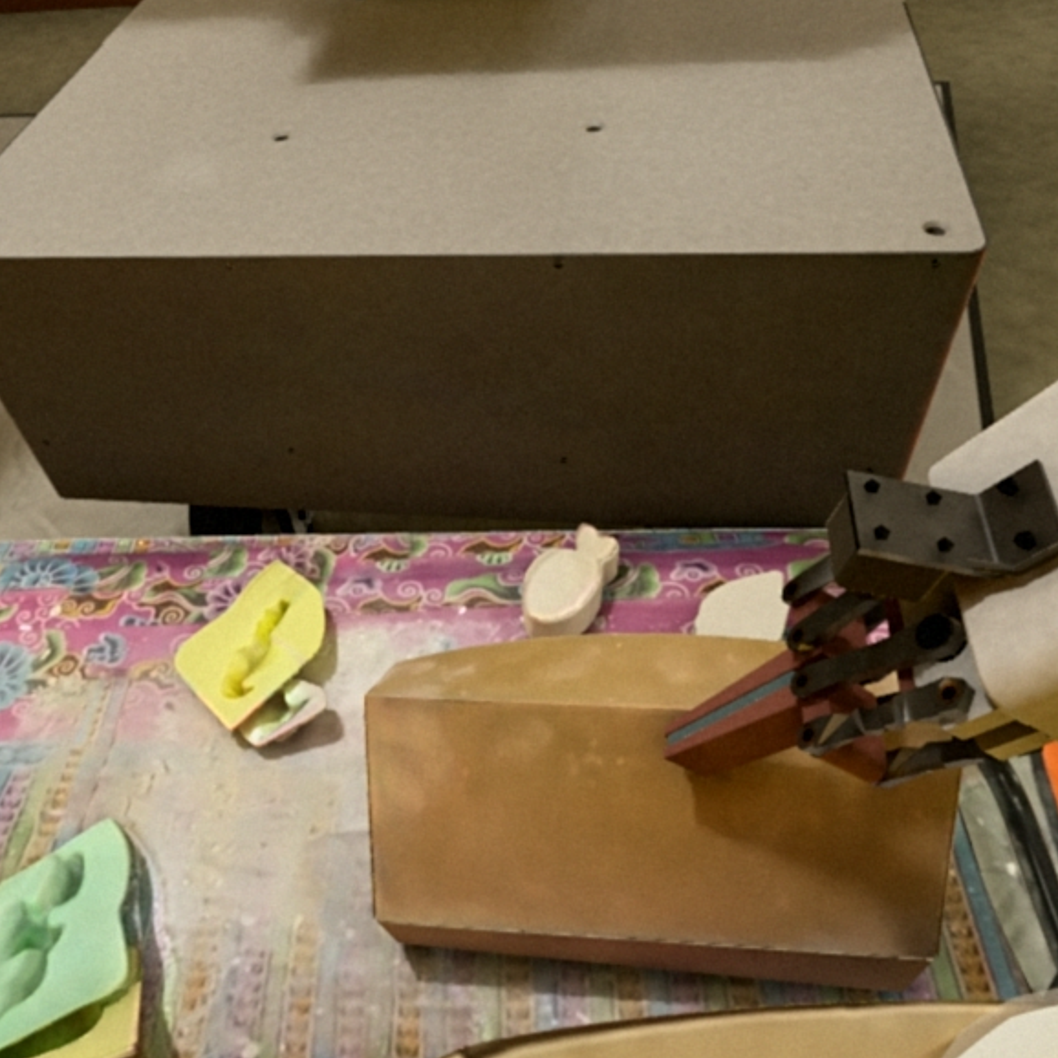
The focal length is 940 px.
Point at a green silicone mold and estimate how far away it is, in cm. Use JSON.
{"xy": [70, 897], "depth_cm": 45.7}
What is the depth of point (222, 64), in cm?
64.8
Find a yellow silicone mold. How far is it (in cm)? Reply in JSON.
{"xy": [231, 683], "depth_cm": 52.5}
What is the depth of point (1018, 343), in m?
0.946
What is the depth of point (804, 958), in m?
0.371
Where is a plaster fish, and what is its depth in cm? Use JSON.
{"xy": [577, 592], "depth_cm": 51.9}
